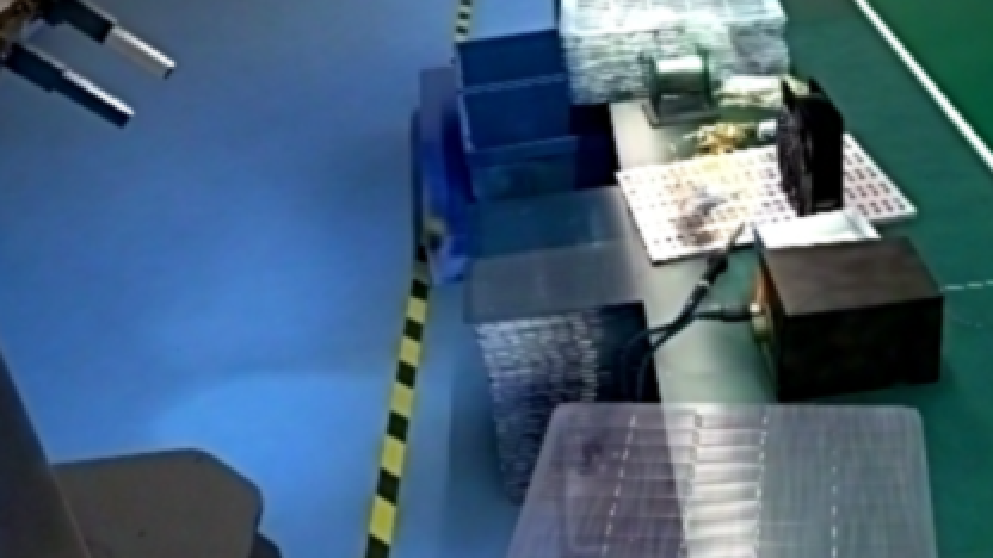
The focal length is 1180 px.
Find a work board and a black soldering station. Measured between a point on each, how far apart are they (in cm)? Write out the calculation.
Work board: at (662, 237), depth ≈ 139.9 cm
Black soldering station: at (853, 327), depth ≈ 108.2 cm
Offset in the image plane ≈ 19.6 cm
Depth offset = 139.9 − 108.2 = 31.7 cm
Straight-line distance = √(offset in the image plane² + depth offset²) = √(19.6² + 31.7²) = 37.3 cm
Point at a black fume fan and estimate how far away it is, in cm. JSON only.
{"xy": [803, 141], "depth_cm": 138.4}
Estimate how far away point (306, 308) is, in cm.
287.0
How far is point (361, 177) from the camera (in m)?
3.499
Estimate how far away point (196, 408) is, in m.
2.544
